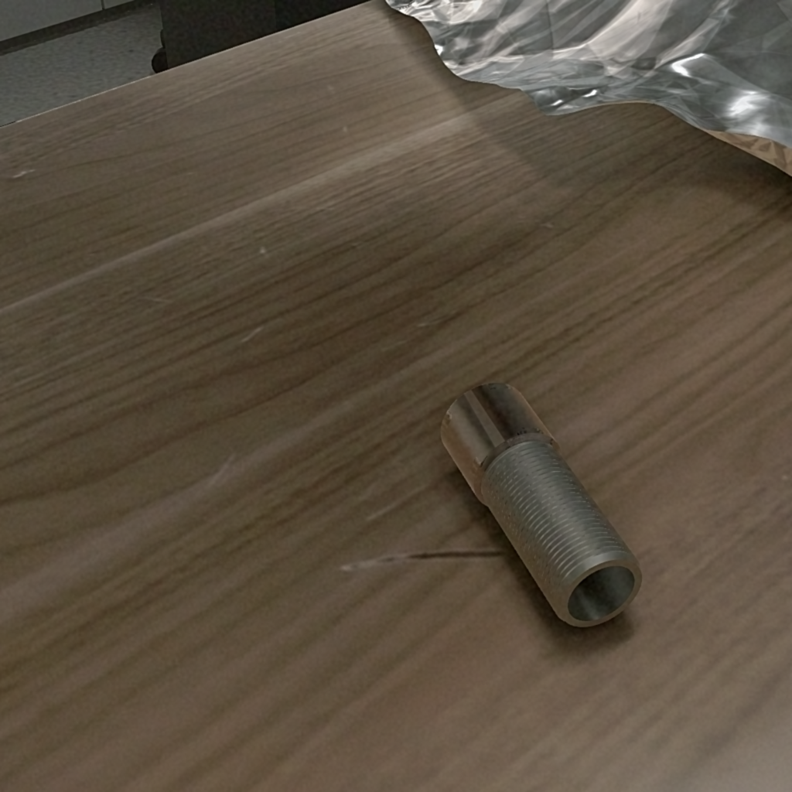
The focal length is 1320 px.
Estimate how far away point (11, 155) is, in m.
0.475
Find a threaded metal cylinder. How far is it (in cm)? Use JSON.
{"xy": [560, 529], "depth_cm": 28.4}
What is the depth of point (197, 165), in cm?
46.6
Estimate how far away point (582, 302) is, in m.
0.391
